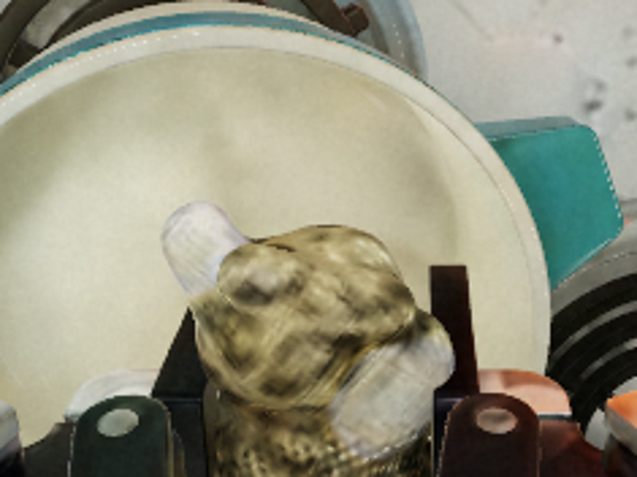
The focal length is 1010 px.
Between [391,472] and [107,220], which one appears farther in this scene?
[107,220]

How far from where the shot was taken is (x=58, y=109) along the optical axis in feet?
0.73

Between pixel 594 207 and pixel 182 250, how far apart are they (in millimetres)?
97

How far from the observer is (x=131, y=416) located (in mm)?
124

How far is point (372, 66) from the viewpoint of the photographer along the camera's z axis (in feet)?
0.56

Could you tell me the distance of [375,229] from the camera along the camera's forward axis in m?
0.24

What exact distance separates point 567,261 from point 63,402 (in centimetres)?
12.5

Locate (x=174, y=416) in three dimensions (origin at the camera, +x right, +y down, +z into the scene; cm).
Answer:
(-1.9, 2.3, 13.5)

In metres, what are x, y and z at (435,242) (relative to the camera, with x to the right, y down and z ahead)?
(0.029, 0.001, 0.246)

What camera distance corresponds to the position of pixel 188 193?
9.17 inches

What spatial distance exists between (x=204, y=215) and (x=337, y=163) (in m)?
0.11

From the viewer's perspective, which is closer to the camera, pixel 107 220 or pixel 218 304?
pixel 218 304

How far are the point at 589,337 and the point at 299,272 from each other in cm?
17.2

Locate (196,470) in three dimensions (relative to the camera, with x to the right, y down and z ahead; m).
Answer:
(-0.016, 0.031, 0.139)

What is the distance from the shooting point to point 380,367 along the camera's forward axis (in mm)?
130

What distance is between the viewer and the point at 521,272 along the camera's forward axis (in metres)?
0.20

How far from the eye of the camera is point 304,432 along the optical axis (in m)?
0.13

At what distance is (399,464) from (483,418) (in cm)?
2.5

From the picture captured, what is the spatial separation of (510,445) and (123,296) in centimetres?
14.0

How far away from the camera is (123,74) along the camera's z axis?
221 millimetres
